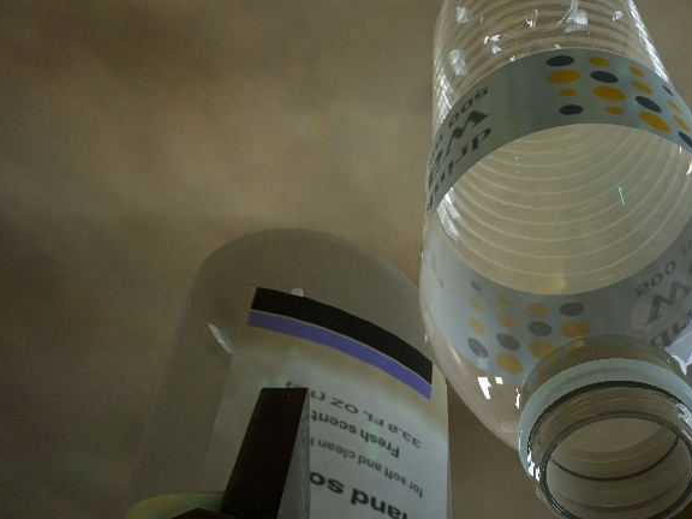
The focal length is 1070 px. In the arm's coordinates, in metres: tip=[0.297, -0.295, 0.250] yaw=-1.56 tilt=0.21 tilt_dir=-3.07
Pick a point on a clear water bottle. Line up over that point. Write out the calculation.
Clear water bottle: pixel (560, 276)
Where the gripper would land: (504, 27)
Error right in the picture ≈ -0.005 m (measured in the arm's xy plane; from this camera angle, the point appears right of the landing spot)
Error up in the picture ≈ 0.018 m (measured in the arm's xy plane; from this camera angle, the point appears below the landing spot)
Picture right, in the arm's axes = (cos(yaw), sin(yaw)) = (cos(-1.56), sin(-1.56)) = (0.011, -1.000)
Picture up, in the arm's axes = (-sin(yaw), cos(yaw)) = (1.000, 0.011)
Move = error right · picture right + error up · picture up = -0.005 · (0.011, -1.000) + 0.018 · (1.000, 0.011) = (0.018, 0.005) m
Target = tip + move = (0.297, -0.295) + (0.018, 0.005) = (0.315, -0.290) m
Distance to move = √(0.018² + 0.005²) = 0.019 m
Already lined up (within 0.02 m)? 0.019 < 0.02, so yes
